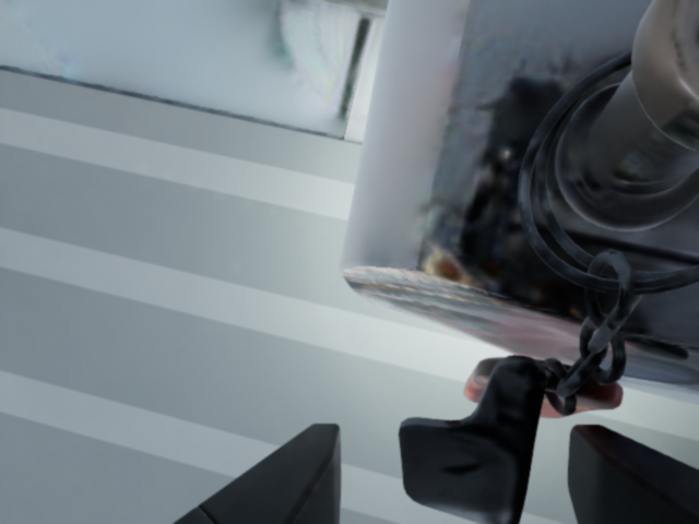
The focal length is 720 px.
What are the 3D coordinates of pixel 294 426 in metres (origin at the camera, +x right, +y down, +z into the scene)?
(-0.023, 0.068, 0.299)

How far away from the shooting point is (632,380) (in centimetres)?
13.3

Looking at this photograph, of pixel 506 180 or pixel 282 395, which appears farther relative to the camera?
pixel 282 395

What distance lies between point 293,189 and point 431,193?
221 millimetres

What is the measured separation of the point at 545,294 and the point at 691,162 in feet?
0.084

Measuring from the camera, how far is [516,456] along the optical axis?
98 mm

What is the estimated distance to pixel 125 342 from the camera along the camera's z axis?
12.24 inches

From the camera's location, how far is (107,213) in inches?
12.56

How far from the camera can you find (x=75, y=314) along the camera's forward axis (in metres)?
0.315

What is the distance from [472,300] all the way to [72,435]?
0.843 ft

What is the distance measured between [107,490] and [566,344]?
0.250 meters

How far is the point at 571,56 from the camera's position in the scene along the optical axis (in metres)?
0.092

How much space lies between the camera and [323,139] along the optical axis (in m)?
0.312

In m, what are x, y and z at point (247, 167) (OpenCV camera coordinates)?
(-0.045, -0.041, 0.314)

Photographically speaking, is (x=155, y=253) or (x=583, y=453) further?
(x=155, y=253)

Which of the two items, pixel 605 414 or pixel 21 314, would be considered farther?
pixel 21 314

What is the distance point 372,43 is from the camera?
31.8 cm
